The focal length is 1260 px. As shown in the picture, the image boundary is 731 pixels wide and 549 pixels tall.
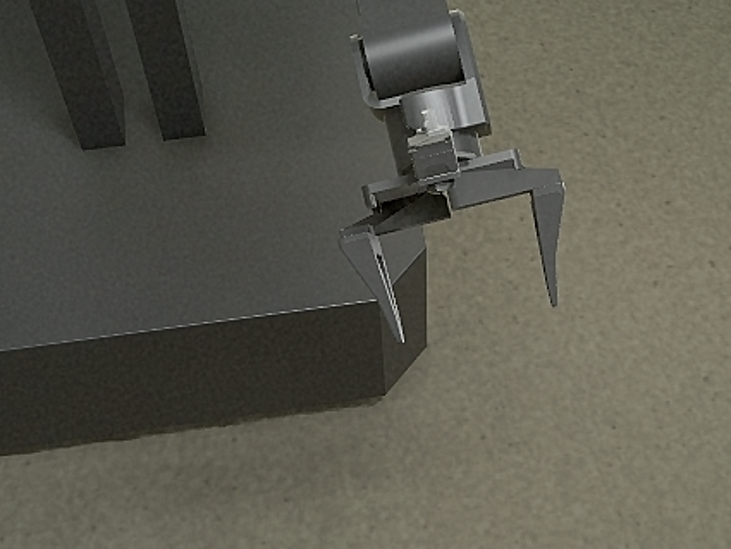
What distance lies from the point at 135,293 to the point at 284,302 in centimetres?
16.3

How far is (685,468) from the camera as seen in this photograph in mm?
1490

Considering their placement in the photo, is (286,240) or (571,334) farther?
(571,334)

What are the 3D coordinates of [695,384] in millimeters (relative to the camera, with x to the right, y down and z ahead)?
(413, 138, 1555)

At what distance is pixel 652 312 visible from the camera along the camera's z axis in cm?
161.9

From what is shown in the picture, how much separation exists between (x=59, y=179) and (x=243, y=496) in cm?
42.5

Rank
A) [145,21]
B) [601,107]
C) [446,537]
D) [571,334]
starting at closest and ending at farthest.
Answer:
[145,21] → [446,537] → [571,334] → [601,107]

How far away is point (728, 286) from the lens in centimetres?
163.6

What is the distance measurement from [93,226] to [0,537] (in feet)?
1.255

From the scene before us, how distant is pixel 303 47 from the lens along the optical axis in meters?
1.579

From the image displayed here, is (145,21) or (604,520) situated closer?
(145,21)

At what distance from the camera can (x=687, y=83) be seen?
1.843 metres

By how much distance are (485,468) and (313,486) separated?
20.7 centimetres

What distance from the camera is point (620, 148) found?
1777 mm

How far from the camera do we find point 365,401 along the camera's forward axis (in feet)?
5.129

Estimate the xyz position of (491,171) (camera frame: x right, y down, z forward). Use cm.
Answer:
(7.8, -6.4, 78.5)

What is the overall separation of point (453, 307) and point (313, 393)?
0.242 metres

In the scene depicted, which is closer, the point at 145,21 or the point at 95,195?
the point at 145,21

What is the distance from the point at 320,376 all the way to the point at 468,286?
0.281 metres

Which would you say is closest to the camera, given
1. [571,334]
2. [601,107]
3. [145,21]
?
[145,21]

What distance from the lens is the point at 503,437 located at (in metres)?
1.525

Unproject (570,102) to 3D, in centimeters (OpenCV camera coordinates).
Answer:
(29.8, -25.1, 183.1)

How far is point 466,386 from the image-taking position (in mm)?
1569
